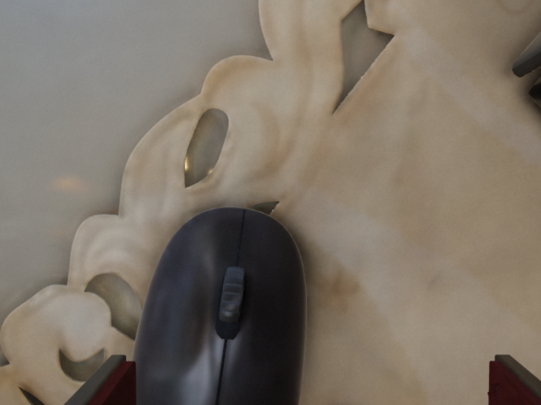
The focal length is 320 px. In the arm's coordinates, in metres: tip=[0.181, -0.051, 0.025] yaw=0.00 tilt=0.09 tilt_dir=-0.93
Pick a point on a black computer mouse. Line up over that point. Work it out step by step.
Black computer mouse: at (235, 403)
Where the gripper would land: (297, 313)
Offset right in the image ≈ -0.021 m
Offset up in the image ≈ -0.020 m
Image right, in the arm's axes = (cos(yaw), sin(yaw)) = (cos(0.00), sin(0.00)) = (1.000, 0.000)
Image up, in the arm's axes = (-sin(yaw), cos(yaw)) = (0.000, 1.000)
Move = offset right × image right + offset up × image up = -0.021 × (1.000, 0.000) + (-0.020) × (0.000, 1.000) = (-0.021, -0.020) m
Goal = tip + move = (0.181, -0.051) + (-0.021, -0.020) = (0.160, -0.071) m
Distance to move = √((-0.021)² + (-0.020)²) = 0.029 m
Lined up already (within 0.02 m)? 0.029 ≥ 0.02, so no
